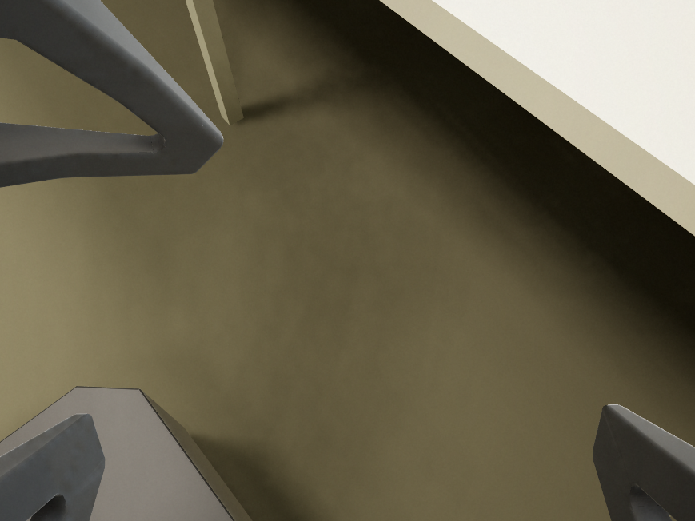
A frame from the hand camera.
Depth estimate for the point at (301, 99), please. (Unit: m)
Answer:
1.37 meters
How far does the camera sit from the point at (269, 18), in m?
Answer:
1.53 meters
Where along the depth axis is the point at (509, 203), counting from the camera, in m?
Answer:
1.18 meters
